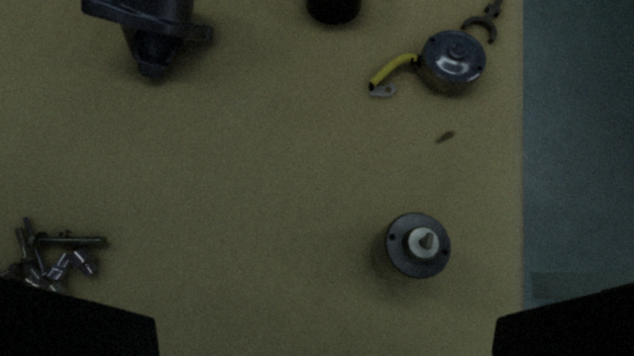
Query: How big is the sideways gap from the hand to the long bolt @ (40,238), and which way? A rough figure will do. Reply in plain English.
Result: Measured sideways from the fingers, the position of the long bolt @ (40,238) is 0.27 m left.
Query: what's the side-to-side gap from the fingers to the point at (260,191)
A rough figure will do. Reply in plain English.
Result: The sideways correction needed to align the end effector with the point at (260,191) is 0.06 m left.
Query: Need to align with the point at (426,116): what's my horizontal and vertical correction? A rough figure will do. Reply in plain English.
Result: The end effector points straight at the point at (426,116) after shifting 0.12 m right and 0.04 m up.
Query: Fingertips to the point at (42,154), what's the distance? A rough figure will do. Reply in plain English.
Result: From the fingertips, the distance to the point at (42,154) comes to 0.41 m.
Query: Does the TCP fall short of the long bolt @ (40,238) after 0.1 m along its heading? Return a boolean.
Result: true
